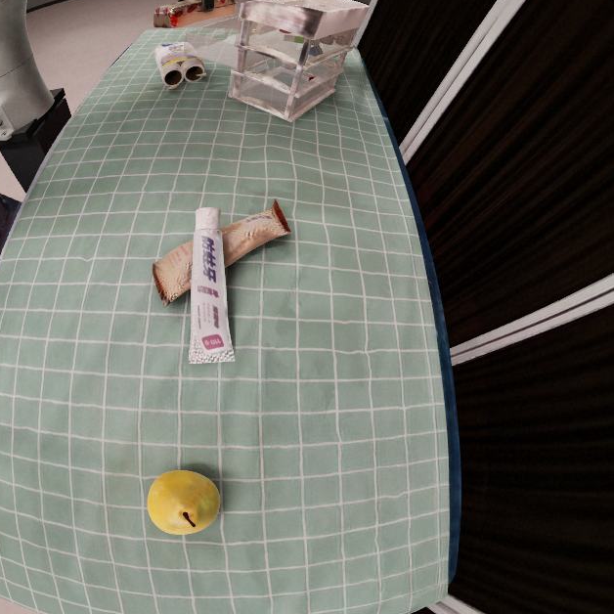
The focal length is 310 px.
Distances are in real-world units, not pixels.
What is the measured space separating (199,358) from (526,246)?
1.779 feet

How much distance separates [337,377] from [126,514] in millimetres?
313

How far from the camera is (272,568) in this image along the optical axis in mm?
275

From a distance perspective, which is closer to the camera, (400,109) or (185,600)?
(185,600)

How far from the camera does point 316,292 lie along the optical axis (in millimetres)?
419

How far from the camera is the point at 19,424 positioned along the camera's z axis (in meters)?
0.255

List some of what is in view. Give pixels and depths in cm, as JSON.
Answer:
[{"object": "food package", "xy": [168, 18], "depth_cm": 34.5}, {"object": "drawer organizer", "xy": [268, 68], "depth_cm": 58.1}, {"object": "white toothpaste tube", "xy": [211, 291], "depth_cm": 34.4}, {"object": "brown snack packet", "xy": [259, 229], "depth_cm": 38.9}, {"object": "yellow pear", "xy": [190, 491], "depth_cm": 24.4}]

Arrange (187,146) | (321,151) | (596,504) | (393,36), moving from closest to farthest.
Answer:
(596,504)
(187,146)
(321,151)
(393,36)

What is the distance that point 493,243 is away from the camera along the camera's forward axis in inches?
20.45

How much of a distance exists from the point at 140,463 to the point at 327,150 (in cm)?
57.9

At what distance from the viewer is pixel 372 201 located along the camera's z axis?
1.679 feet

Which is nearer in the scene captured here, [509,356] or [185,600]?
[185,600]

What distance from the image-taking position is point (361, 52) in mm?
940

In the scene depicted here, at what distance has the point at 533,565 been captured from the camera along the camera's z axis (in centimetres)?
24.8

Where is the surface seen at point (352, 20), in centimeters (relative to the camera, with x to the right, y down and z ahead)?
(8.7, -54.9, 41.5)

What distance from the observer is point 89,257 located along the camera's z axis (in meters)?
0.358

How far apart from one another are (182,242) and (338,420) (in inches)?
12.22

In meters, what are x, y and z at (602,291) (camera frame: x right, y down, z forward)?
(0.418, -0.033, 0.302)
